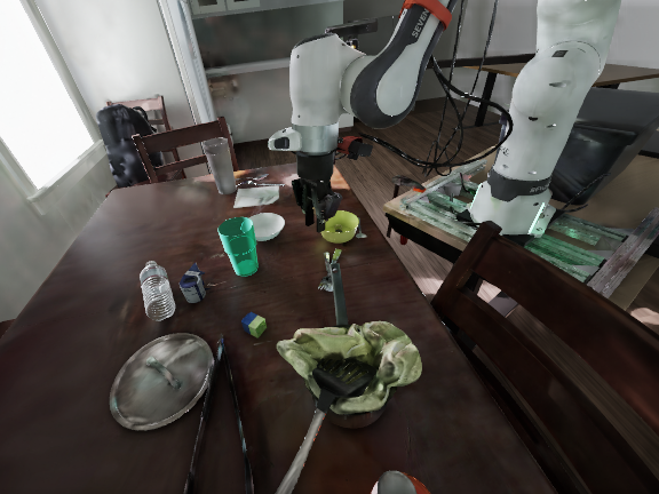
Q: What distance separates the chair located at (648, 369) from the camera (millimetres)? Answer in a sentence.
A: The depth at the chair located at (648, 369) is 404 mm.
Q: Which one is less deep in the scene, the silver pot lid located at (142, 403) or the small blue container located at (189, 286)? Answer in a sentence.
A: Checking the silver pot lid located at (142, 403) against the small blue container located at (189, 286), the one with less depth is the silver pot lid.
Q: Which is nearer to the camera, would you say: the black utensils located at (207, 406) or point (363, 485)? Answer in a sentence.
A: From the camera's viewpoint, the closer of the black utensils located at (207, 406) and point (363, 485) is point (363, 485).
Q: How far is the light green towel located at (311, 342) from where the picture was taken (millimetres)? Answer in a sentence.
A: In this image, the depth of the light green towel located at (311, 342) is roughly 493 mm.
Q: please estimate depth for point (230, 186)
Report lengths in millimetres. Answer in a sentence.
A: Judging by eye, point (230, 186) is 1117 mm from the camera.
